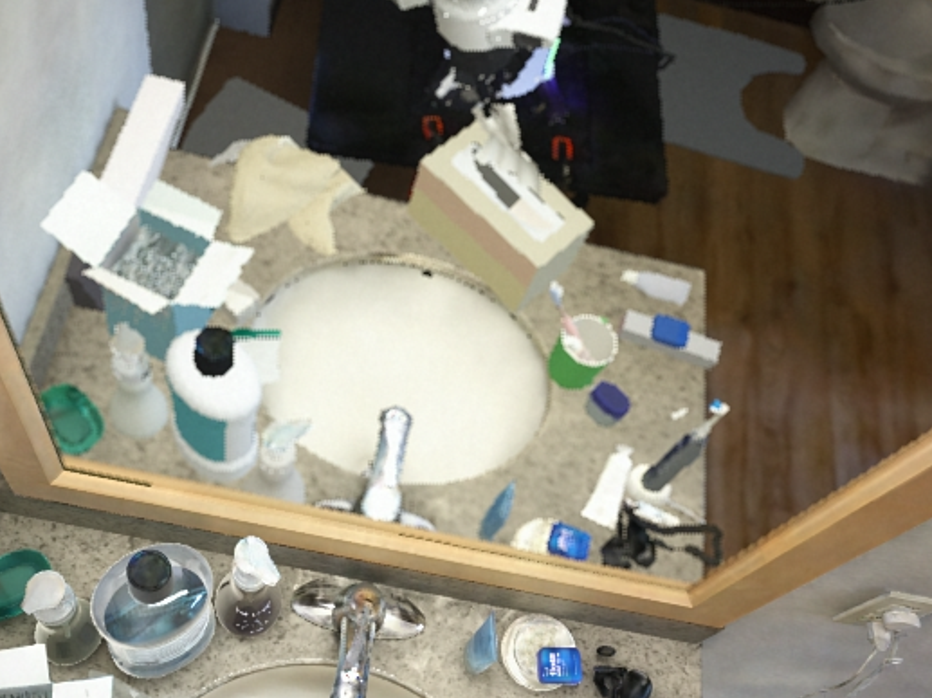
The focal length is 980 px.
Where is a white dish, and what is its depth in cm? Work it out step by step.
Location: (521, 652)
Opposite edges: (522, 685), (548, 615)
Apparent span = sqrt((548 - 522)^2 + (685 - 615)^2) = 75 px
Actual span ≈ 9.1 cm
Depth = focal length * actual span / apparent span = 980 * 9.1 / 75 = 118.9 cm
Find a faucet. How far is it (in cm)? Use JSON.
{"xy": [368, 603], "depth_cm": 107.3}
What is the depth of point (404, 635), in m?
1.164
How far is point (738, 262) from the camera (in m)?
0.574
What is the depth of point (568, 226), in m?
0.568
